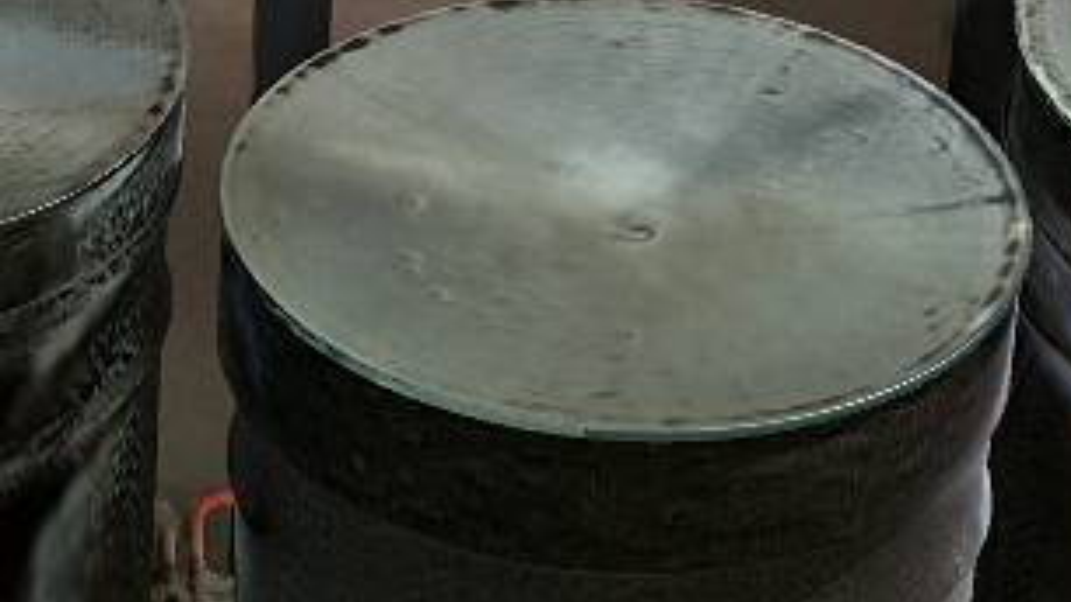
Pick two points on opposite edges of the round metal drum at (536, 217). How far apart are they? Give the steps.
Actual size ≈ 38.5 cm
Endpoints: (217, 217), (1028, 217)
Size in pixels = 1028 - 217 = 811 px
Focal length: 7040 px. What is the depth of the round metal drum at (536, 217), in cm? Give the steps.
Depth = focal length × actual size / size in pixels = 7040 × 38.5 / 811 = 334.2 cm
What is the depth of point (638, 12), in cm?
349.9
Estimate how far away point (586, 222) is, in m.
3.34
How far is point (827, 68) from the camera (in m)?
3.47
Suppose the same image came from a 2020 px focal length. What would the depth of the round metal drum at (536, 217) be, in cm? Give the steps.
Depth = focal length × actual size / size in pixels = 2020 × 38.5 / 811 = 95.9 cm
